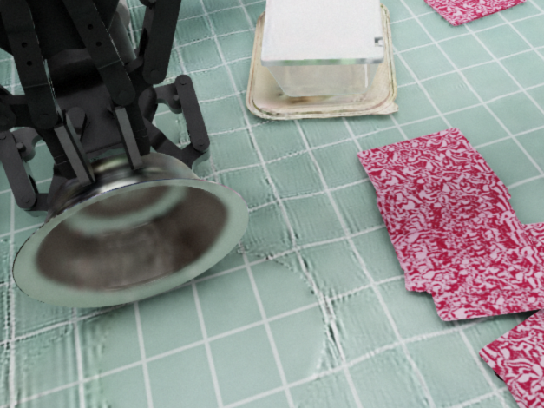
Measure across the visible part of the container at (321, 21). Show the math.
True span: about 9.8 cm
Edges: (263, 28), (381, 24)
Apparent span = sqrt((381 - 263)^2 + (28 - 24)^2) = 118 px
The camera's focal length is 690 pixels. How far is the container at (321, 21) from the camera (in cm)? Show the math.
Distance = focal length * true span / apparent span = 690 * 9.8 / 118 = 57.3 cm
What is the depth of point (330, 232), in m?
0.492
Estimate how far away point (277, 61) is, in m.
0.550
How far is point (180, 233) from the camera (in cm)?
45.6
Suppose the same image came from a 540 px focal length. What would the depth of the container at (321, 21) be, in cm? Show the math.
Distance = focal length * true span / apparent span = 540 * 9.8 / 118 = 44.8 cm
